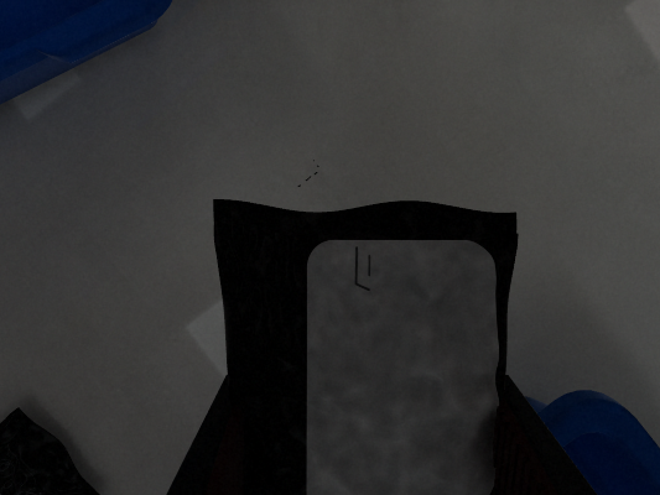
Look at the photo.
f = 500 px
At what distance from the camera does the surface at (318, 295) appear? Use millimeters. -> 130
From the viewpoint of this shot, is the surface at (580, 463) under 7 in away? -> No
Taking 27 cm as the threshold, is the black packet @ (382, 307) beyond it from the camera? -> No
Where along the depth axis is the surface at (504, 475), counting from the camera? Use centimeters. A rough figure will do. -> 12
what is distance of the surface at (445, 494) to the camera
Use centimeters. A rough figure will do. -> 13
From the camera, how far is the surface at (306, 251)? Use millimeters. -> 134
